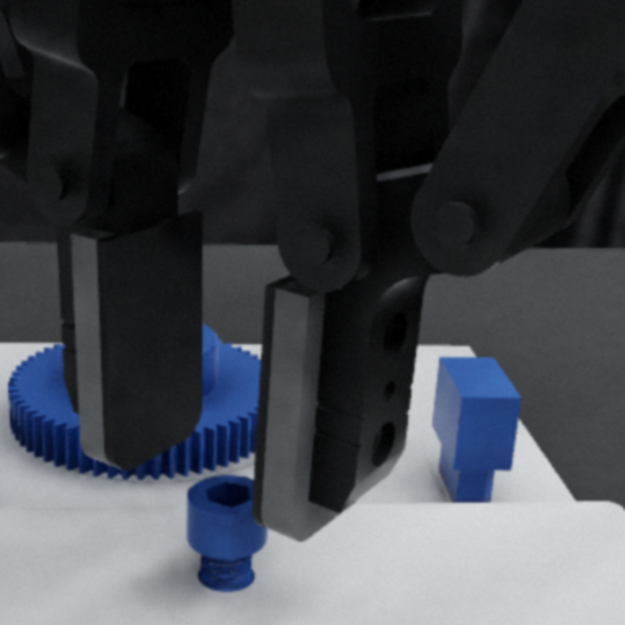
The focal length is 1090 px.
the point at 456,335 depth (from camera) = 0.34 metres
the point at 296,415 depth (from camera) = 0.14 metres
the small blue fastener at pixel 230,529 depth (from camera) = 0.17 metres
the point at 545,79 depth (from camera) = 0.11 metres
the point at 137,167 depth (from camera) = 0.16 metres
